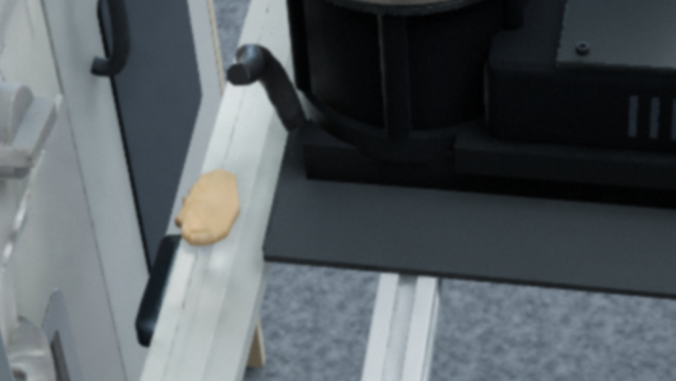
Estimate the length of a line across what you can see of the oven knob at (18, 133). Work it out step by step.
Actual span ≈ 4.0 cm
Opposite edges: (18, 83), (18, 179)
Span in the image = 179 - 83 = 96 px
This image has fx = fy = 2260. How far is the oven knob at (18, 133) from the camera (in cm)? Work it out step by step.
Depth = focal length · actual span / span in the image = 2260 · 4.0 / 96 = 94.2 cm
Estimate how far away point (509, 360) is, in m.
1.580
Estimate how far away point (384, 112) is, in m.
0.779
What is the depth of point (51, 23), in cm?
103.1
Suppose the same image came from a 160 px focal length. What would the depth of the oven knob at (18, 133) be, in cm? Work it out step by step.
Depth = focal length · actual span / span in the image = 160 · 4.0 / 96 = 6.7 cm
